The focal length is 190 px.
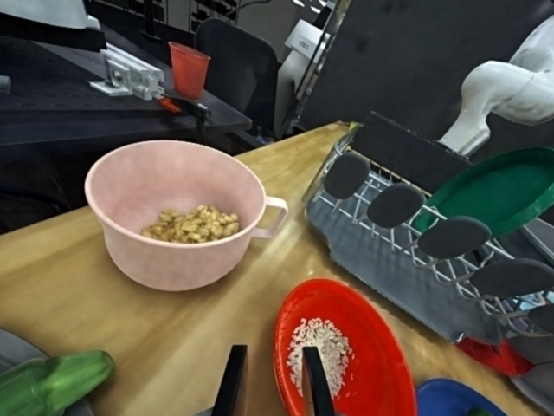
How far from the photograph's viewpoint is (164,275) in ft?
0.44

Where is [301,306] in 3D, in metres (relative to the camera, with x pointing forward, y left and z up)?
(0.178, -0.024, -0.094)

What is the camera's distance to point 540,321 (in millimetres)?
184

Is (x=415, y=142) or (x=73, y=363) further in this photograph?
(x=415, y=142)

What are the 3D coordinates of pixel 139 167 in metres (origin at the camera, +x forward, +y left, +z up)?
(0.172, 0.126, 0.037)

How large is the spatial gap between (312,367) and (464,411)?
241mm

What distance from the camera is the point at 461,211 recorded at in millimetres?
315

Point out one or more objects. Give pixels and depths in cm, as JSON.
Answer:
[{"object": "dish rack", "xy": [344, 213], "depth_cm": 27.6}, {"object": "small red bowl", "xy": [366, 394], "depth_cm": 14.9}, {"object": "red cup", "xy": [188, 66], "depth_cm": 38.2}, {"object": "pink bowl", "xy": [134, 182], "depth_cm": 17.4}]

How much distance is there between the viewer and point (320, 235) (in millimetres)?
262

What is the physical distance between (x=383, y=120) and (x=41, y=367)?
1.863ft

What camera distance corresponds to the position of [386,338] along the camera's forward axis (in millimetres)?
160

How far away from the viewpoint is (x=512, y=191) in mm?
261

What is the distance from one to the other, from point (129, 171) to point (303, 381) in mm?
196

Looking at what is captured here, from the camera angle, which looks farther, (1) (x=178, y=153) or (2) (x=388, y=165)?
(2) (x=388, y=165)

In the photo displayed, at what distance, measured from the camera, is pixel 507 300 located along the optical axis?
31.8cm

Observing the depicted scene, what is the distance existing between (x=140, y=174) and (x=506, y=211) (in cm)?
44.1

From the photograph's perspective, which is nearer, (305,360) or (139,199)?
(305,360)

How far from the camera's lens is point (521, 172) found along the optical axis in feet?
0.89
